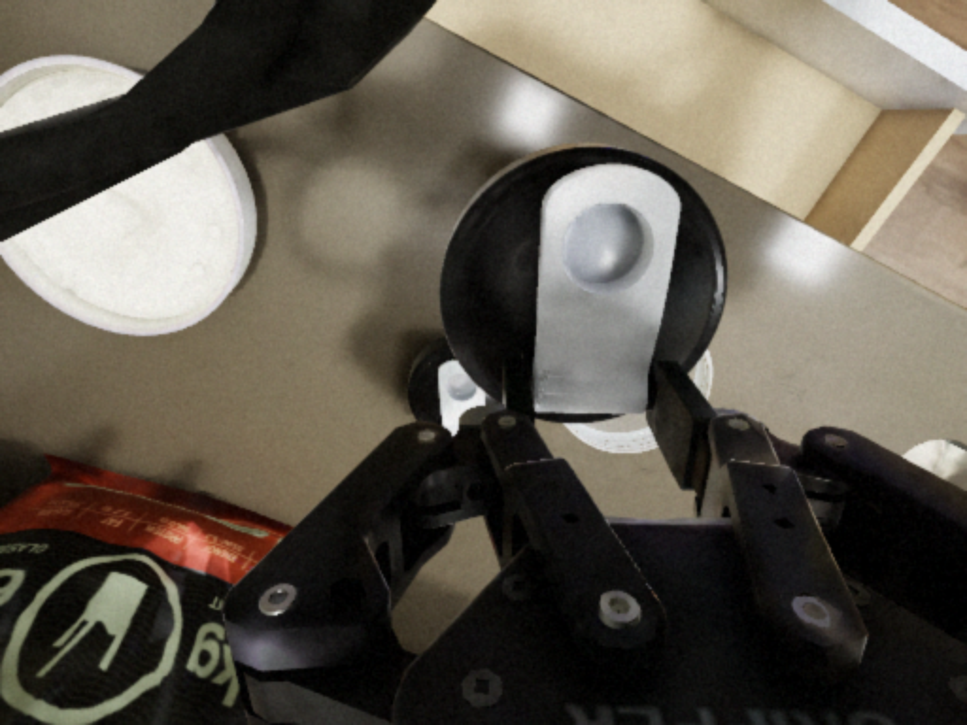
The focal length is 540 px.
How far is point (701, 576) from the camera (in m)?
0.084
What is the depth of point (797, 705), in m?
0.065
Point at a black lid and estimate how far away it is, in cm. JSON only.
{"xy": [635, 235], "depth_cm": 14.5}
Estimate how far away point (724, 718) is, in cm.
6.4
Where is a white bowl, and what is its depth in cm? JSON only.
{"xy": [244, 221], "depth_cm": 33.3}
